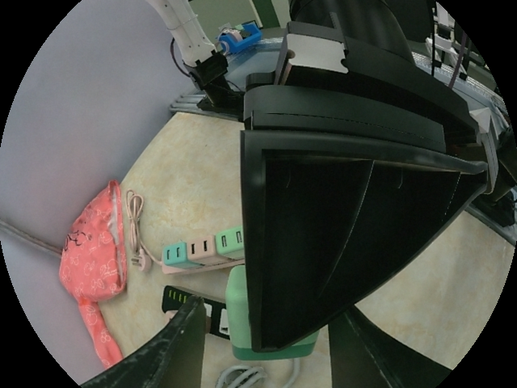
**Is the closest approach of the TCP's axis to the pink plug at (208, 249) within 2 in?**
no

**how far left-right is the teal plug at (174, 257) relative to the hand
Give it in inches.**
left by 4.2 in

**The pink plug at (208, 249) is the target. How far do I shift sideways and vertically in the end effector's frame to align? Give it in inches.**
left by 2.4 in; down by 0.4 in

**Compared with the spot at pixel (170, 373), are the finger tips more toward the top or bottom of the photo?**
top

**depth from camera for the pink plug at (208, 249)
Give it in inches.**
around 7.4 in

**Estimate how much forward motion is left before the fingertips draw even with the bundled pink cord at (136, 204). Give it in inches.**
around 12.1 in

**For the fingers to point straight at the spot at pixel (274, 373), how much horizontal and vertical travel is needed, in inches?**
right by 0.6 in; down by 7.3 in

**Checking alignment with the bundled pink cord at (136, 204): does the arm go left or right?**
left

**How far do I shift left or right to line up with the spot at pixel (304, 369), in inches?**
right by 2.2 in

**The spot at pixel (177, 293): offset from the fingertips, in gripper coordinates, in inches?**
left by 4.9 in; down by 3.9 in; forward by 5.6 in

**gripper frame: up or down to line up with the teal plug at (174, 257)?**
down

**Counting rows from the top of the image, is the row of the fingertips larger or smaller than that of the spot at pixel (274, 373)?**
smaller

